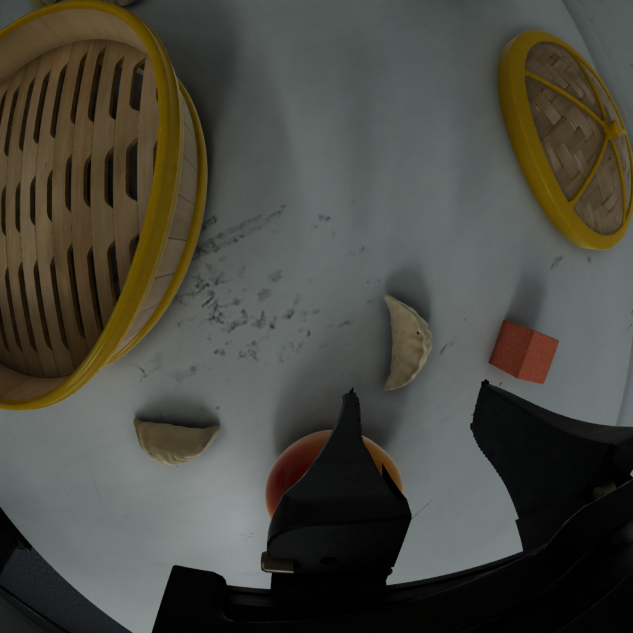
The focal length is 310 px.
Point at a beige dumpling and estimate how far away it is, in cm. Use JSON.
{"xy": [418, 340], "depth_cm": 16.3}
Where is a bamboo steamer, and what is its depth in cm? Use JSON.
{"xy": [162, 233], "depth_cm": 10.1}
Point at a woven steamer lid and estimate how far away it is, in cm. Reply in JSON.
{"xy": [566, 124], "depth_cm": 15.0}
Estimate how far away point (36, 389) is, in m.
0.117
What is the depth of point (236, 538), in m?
0.206
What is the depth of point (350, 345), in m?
0.185
